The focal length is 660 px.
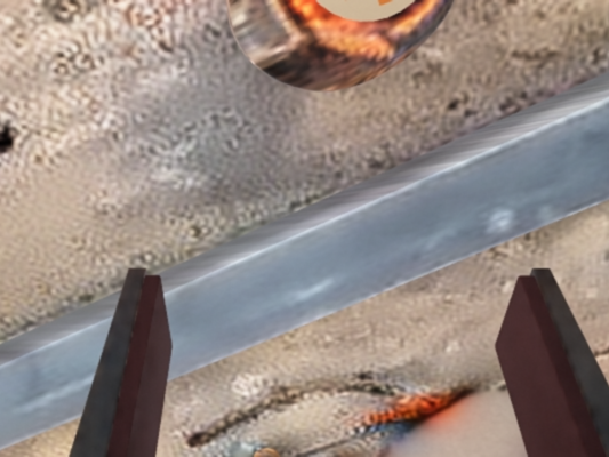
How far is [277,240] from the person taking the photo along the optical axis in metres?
0.241

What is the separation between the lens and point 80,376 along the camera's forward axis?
258mm

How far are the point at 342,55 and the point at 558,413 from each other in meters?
0.125

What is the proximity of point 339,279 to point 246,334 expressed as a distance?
0.042 m

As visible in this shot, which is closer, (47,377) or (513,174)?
(513,174)

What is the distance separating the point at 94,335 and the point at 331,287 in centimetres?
9.3

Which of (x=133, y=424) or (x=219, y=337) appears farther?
(x=219, y=337)

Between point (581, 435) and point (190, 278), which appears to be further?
point (190, 278)

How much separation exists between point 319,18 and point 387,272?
0.308 ft

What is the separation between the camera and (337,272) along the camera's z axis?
0.242m

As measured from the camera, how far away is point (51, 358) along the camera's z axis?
255 millimetres

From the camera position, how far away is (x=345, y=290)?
24.5 cm

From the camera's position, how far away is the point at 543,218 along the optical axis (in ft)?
0.774

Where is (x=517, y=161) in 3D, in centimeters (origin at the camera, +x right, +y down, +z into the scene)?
(7.2, -2.3, 22.8)

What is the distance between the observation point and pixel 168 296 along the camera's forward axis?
24.5cm

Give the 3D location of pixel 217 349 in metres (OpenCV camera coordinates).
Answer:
(-0.033, 0.046, 0.254)

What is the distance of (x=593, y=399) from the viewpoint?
113 mm
